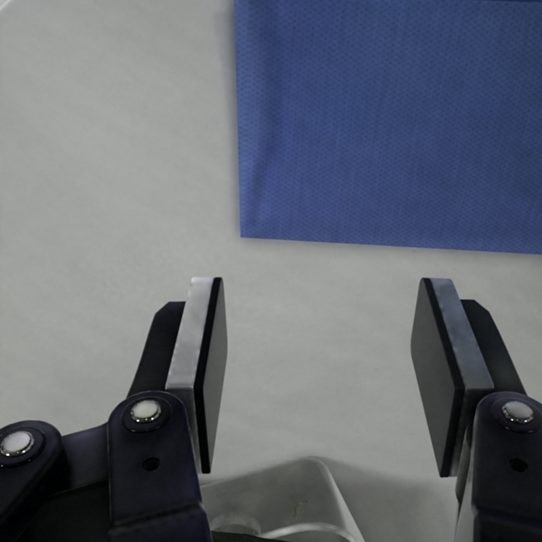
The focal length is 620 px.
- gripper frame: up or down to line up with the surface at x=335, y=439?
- Down
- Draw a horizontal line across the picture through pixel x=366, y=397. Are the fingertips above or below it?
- Above
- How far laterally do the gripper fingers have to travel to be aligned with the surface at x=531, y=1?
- Right: 3.2 inches
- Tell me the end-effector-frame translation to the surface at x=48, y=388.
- Left: 5.2 inches, down: 5.5 inches and forward: 4.8 inches
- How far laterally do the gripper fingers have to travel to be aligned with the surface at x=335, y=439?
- Right: 0.7 inches
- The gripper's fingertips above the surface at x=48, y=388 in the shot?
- Yes
